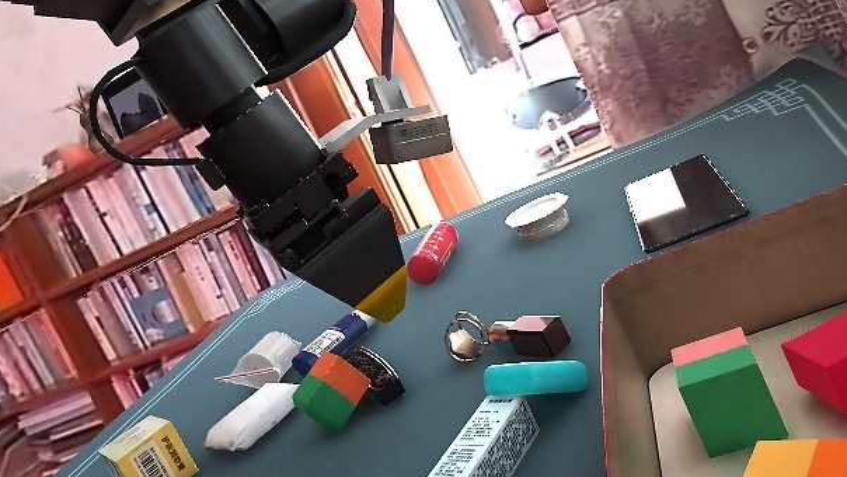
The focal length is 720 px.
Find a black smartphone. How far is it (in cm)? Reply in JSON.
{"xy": [659, 215], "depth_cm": 59.7}
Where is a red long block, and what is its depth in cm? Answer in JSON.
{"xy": [826, 366], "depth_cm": 27.5}
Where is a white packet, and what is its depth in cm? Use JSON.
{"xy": [260, 406], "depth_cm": 56.2}
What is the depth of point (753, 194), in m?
0.56
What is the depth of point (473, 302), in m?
0.62
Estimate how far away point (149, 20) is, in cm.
40.1
